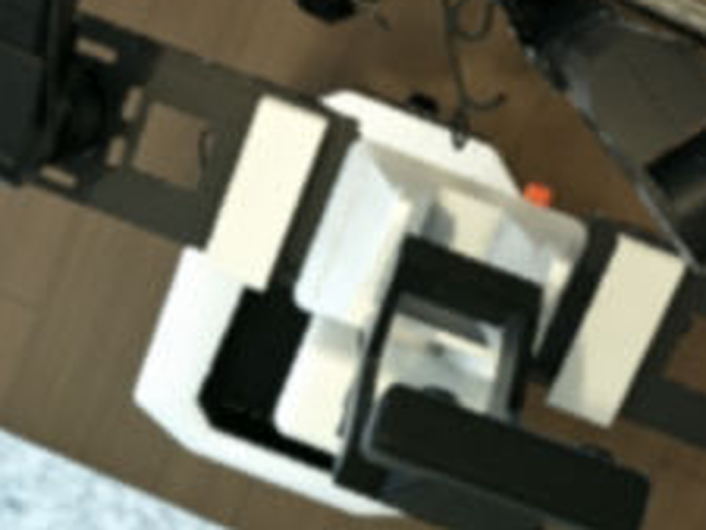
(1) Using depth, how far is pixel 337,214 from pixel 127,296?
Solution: about 4.1 feet
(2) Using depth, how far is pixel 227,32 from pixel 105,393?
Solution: about 2.3 feet
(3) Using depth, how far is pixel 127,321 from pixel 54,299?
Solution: about 0.5 feet
